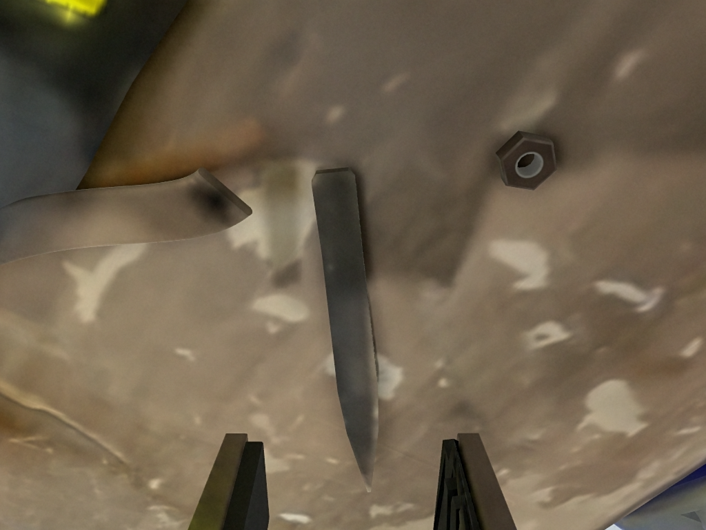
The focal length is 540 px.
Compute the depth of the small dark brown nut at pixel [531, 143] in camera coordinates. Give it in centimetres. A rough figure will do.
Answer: The camera is 11 cm from the small dark brown nut at pixel [531, 143].
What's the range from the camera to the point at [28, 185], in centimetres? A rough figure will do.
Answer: 11 cm or so.
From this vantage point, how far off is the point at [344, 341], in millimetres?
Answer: I'd estimate 144 mm.
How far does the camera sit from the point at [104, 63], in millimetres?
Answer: Approximately 101 mm.
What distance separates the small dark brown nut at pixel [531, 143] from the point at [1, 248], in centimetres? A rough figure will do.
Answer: Close to 11 cm.
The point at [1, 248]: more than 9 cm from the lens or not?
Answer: Yes.
